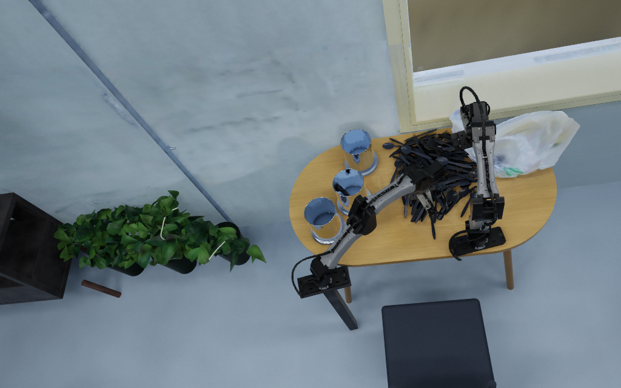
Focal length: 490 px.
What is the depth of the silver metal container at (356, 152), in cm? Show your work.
True size ≈ 12.2 cm
Edge pixels: (344, 155), (372, 150)
Apparent size = sqrt((372 - 344)^2 + (155 - 150)^2) = 28 px
Depth = focal length * true size / apparent size = 490 * 12.2 / 28 = 213.5 cm
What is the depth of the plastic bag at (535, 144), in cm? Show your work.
True size ≈ 22.9 cm
Edge pixels: (528, 113), (541, 169)
Apparent size = sqrt((541 - 528)^2 + (169 - 113)^2) = 57 px
Depth = focal length * true size / apparent size = 490 * 22.9 / 57 = 196.9 cm
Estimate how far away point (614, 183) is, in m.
2.637
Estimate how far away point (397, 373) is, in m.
2.014
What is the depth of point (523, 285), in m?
2.501
